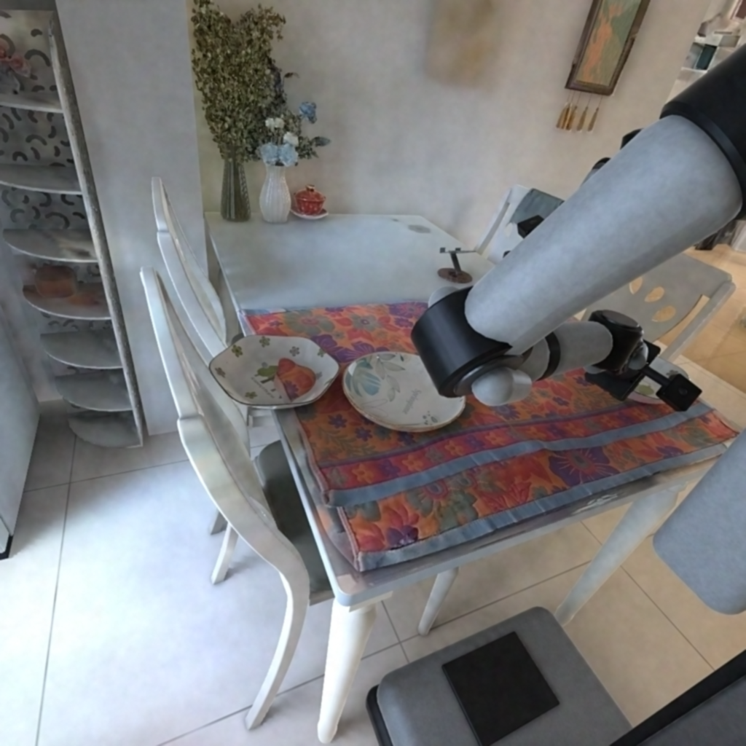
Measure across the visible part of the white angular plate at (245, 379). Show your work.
True size ≈ 19.9 cm
Edges: (209, 368), (337, 375)
Size in the image = √((337 − 209)² + (375 − 368)²) = 128 px
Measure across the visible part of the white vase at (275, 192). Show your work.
True size ≈ 16.6 cm
Edges: (275, 165), (275, 222)
Size in the image = 222 − 165 = 57 px
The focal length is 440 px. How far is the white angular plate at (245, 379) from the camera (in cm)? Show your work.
Depth = focal length × true size ÷ size in the image = 440 × 19.9 ÷ 128 = 68.4 cm
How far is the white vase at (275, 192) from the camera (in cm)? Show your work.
Depth = focal length × true size ÷ size in the image = 440 × 16.6 ÷ 57 = 128.1 cm
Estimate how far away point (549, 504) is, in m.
0.597
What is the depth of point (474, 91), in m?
1.559
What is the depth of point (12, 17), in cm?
98.9
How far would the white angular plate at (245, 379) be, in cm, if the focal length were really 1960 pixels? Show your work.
Depth = focal length × true size ÷ size in the image = 1960 × 19.9 ÷ 128 = 304.7 cm
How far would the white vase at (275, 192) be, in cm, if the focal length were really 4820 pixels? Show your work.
Depth = focal length × true size ÷ size in the image = 4820 × 16.6 ÷ 57 = 1403.7 cm
